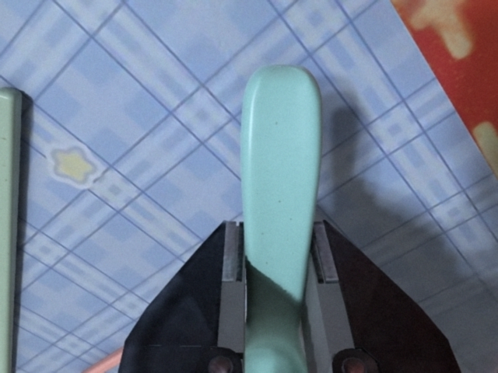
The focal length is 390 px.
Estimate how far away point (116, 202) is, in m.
0.165
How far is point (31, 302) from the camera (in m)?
0.200
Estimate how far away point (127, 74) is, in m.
0.135
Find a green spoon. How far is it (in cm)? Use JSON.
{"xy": [264, 151], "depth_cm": 8.0}
